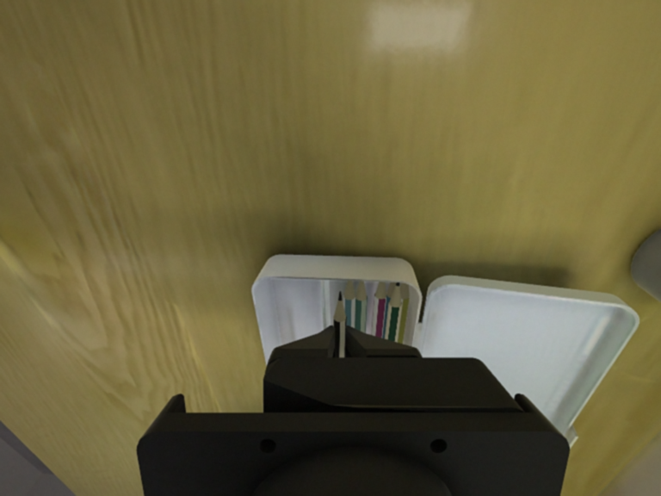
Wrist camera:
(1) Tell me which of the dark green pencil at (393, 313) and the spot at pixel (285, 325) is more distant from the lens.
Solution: The spot at pixel (285, 325).
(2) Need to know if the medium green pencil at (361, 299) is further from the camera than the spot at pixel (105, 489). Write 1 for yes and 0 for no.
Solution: 0
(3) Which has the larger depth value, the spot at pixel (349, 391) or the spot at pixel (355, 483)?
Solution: The spot at pixel (349, 391).
